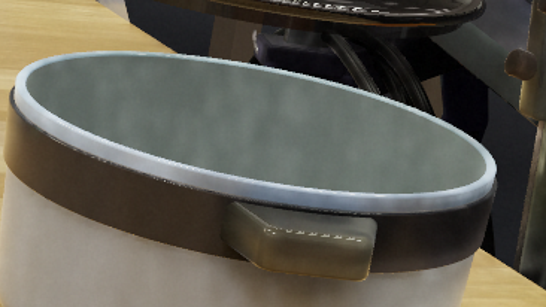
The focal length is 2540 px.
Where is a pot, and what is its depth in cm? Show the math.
Location: (130, 206)
Opposite edges: (3, 194), (468, 278)
Size in the image = √((468 − 3)² + (278 − 194)²) = 473 px
Physical size ≈ 11.7 cm
Distance from the camera = focal length × physical size / size in the image = 2540 × 11.7 / 473 = 62.8 cm
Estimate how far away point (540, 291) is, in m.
0.773
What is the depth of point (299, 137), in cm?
71.0
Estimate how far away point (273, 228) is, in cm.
57.7
